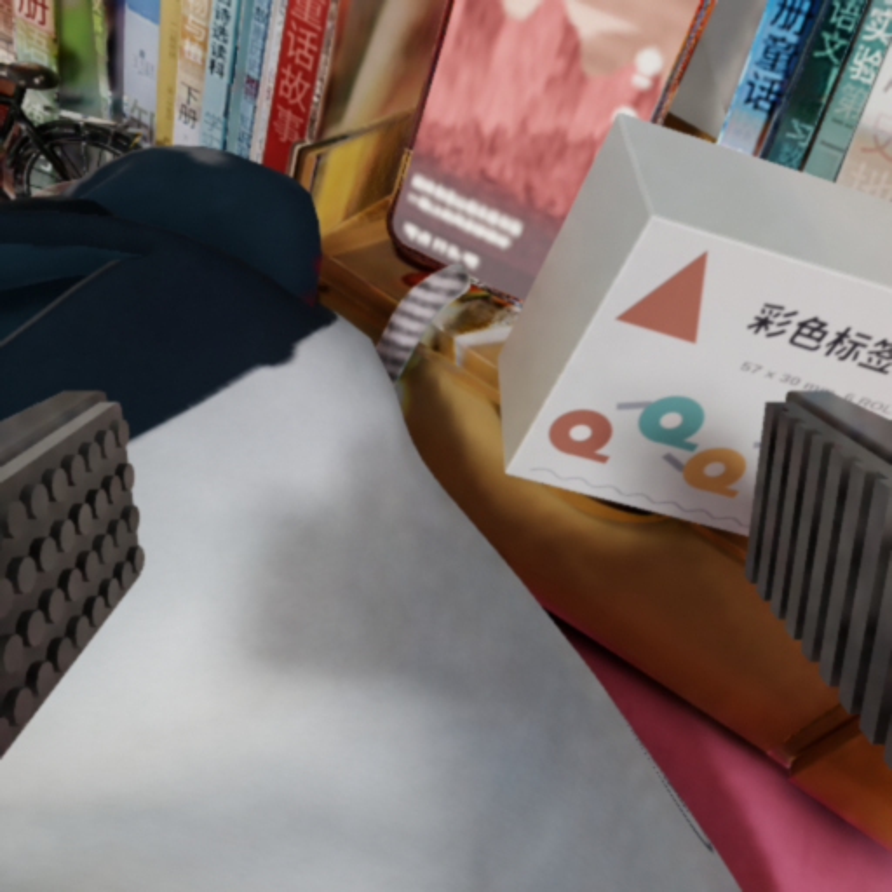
The side-to-side move that centers the gripper on the black miniature bicycle is 15 cm to the left.
In the eye-in-hand camera, the up/down gap between the gripper's aim and the storybook at pixel (227, 86) is 7 cm up.
The gap from the gripper tips to the point at (441, 540) is around 11 cm.
Seen from the wrist camera, the storybook at pixel (227, 86) is offset from the fingertips by 8 cm to the left.
Relative to the jaws, the side-to-side position of the point at (669, 502) is 7 cm to the right.
The lateral offset of the point at (668, 143) from the gripper fingertips is 6 cm to the right.
Along the tool axis, the storybook at pixel (227, 86) sits beyond the tool tip by 24 cm.
Moving straight along its axis, the tool tip reaches the level of the black miniature bicycle after 26 cm.
